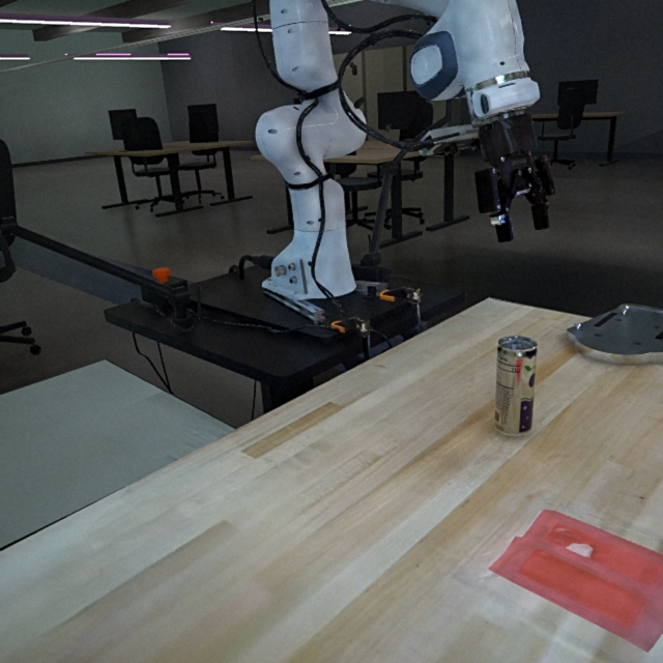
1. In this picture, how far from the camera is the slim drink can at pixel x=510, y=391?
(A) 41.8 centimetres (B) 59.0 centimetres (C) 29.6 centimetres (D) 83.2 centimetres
(D) 83.2 centimetres
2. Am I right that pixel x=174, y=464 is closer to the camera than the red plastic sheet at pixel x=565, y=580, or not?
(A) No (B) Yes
(A) No
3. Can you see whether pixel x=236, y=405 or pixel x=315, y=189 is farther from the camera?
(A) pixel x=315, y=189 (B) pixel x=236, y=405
(B) pixel x=236, y=405
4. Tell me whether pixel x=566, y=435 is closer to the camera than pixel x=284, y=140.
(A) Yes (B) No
(A) Yes
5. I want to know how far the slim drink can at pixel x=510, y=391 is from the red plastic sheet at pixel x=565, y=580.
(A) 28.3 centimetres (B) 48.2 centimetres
(A) 28.3 centimetres
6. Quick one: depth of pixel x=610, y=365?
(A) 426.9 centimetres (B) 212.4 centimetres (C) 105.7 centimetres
(C) 105.7 centimetres
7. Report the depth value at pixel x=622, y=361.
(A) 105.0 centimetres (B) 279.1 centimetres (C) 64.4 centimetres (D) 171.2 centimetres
(A) 105.0 centimetres
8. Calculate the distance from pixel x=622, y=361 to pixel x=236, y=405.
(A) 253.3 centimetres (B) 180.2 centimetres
(B) 180.2 centimetres
